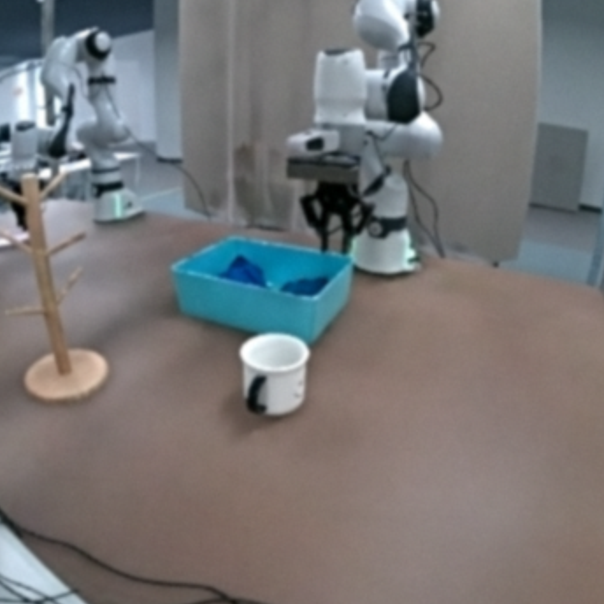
how far behind the white mug near x=274, y=376, depth-wise, is the cyan box near x=302, y=316 in cm?
About 18.9cm further away.

I need to know which is nearer the camera, the spot at pixel x=150, y=285 or the wooden mug stand near x=50, y=376.
Pretty sure it's the wooden mug stand near x=50, y=376.

Looking at this photo, what's the depth of the spot at pixel x=322, y=123 in cm?
Around 67.0cm.

In the actual world, the wooden mug stand near x=50, y=376 is how far from the cyan box near x=302, y=316 in cm?
Around 44.9cm, point to point.

Camera distance of the spot at pixel x=44, y=571 in cm?
34.6cm.

Q: distance between the spot at pixel x=150, y=285 and the white mug near x=274, y=376 in cm?
Best guess: 56.8cm.

Which is nearer to us in this shot, the spot at pixel x=60, y=350 or the spot at pixel x=427, y=132?
Should be the spot at pixel x=60, y=350.

